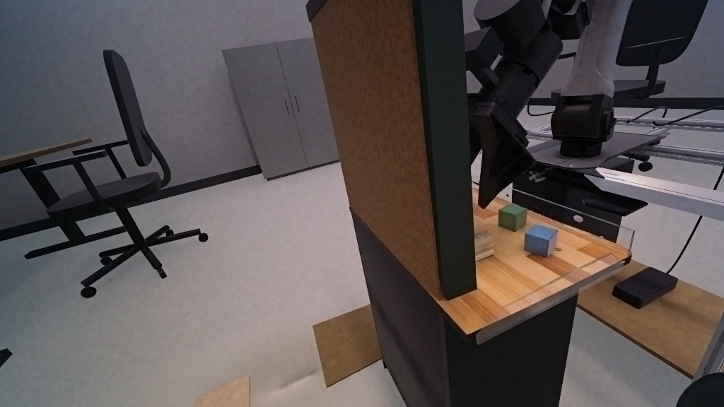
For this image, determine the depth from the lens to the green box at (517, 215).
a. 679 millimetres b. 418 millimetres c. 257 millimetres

b

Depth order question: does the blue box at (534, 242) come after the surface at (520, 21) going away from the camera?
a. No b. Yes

b

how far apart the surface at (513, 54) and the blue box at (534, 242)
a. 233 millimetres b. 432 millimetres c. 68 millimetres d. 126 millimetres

a

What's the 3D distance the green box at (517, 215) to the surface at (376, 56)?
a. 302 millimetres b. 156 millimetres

a

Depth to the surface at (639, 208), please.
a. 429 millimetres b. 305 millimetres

a

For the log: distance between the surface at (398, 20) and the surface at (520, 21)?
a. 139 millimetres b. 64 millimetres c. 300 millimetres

a

